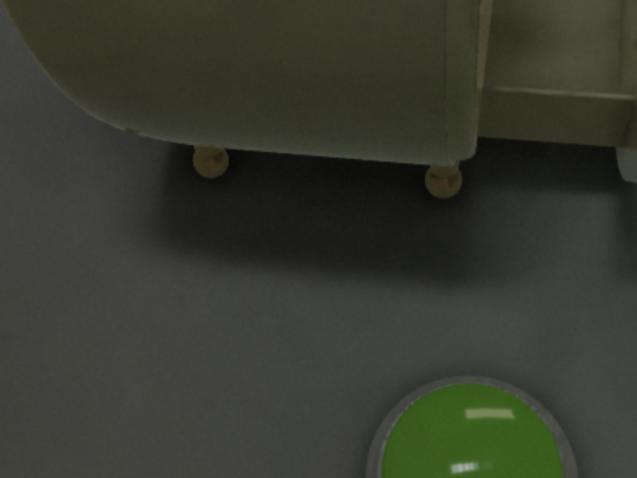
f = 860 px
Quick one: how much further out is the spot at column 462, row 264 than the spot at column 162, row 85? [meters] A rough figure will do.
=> about 0.09 m
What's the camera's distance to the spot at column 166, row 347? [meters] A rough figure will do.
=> about 0.40 m
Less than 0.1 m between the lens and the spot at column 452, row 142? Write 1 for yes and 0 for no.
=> 0
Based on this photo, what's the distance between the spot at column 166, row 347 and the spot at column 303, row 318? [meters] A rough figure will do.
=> about 0.06 m
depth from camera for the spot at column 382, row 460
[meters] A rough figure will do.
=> about 0.34 m
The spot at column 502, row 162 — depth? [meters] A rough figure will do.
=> about 0.42 m
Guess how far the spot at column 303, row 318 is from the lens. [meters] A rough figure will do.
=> about 0.40 m
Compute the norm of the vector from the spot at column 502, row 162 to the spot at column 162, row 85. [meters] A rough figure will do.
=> about 0.18 m
